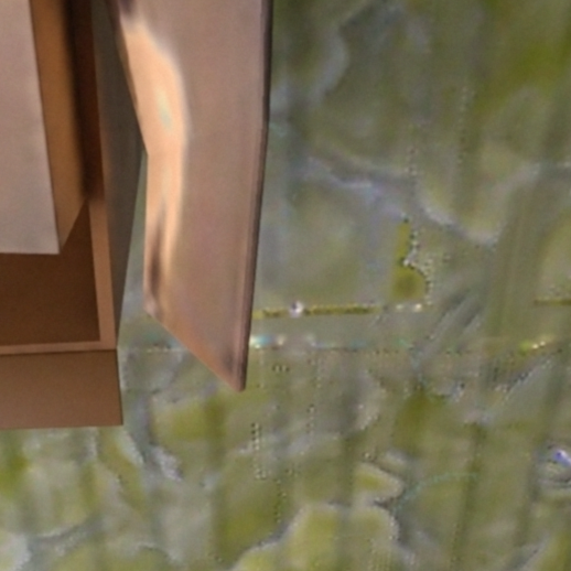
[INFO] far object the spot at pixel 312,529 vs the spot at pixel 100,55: the spot at pixel 312,529
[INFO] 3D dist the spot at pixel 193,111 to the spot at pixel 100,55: 0.041 m
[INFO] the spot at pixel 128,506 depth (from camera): 0.402 m
